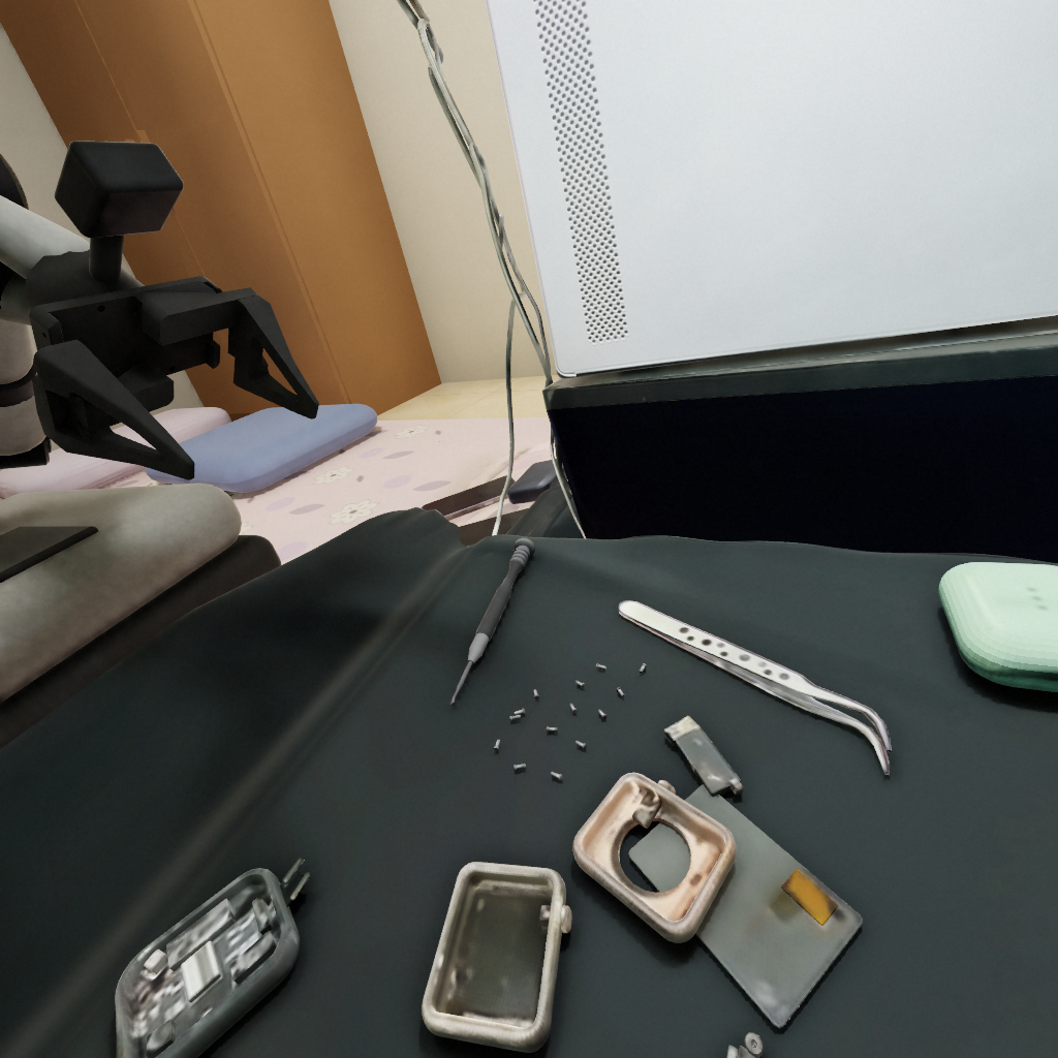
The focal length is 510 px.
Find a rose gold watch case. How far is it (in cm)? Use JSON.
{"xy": [646, 804], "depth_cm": 16.1}
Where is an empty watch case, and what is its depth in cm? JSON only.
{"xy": [524, 908], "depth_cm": 14.6}
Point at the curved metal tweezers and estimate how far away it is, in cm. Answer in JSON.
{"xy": [713, 645], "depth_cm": 21.3}
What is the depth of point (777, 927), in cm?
13.1
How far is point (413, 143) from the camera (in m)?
1.618
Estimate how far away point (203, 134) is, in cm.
144.1
